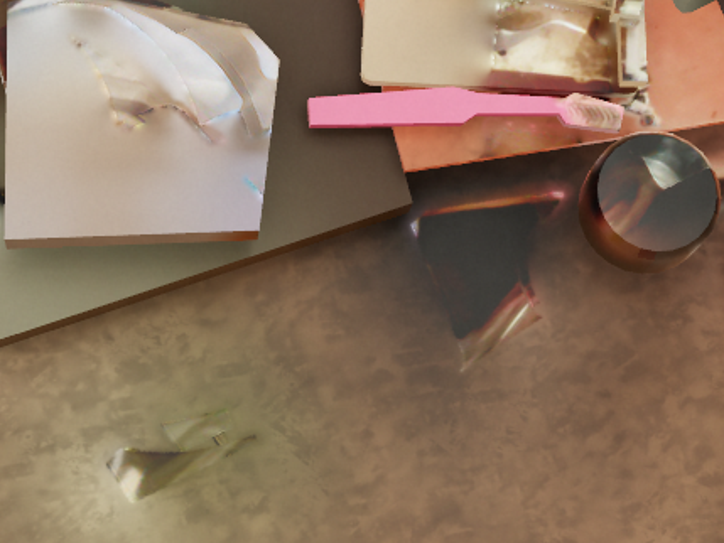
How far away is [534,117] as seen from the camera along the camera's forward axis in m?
1.018

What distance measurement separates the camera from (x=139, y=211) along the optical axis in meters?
0.963

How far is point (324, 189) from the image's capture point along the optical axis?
3.307ft

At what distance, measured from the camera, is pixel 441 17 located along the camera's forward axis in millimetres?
1020

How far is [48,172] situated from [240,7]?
0.122 metres

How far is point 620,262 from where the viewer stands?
1.014m

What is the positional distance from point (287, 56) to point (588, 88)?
0.132 meters

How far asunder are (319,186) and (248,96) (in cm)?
5.5

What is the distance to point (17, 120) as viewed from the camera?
96.7cm

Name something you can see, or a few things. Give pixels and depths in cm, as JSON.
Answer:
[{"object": "silvery-grey squarish block", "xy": [100, 140], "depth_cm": 96.9}, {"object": "pink toothbrush", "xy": [334, 113], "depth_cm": 100.6}, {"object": "dark jar", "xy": [664, 199], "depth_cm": 100.0}]

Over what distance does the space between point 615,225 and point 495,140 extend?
6.5 centimetres

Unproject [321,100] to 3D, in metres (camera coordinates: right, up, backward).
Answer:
(-0.017, 0.074, -1.007)

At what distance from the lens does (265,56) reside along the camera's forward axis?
0.984 metres

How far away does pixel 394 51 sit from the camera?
101.4 centimetres

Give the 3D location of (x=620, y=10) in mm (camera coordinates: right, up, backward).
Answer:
(112, 113, -1013)
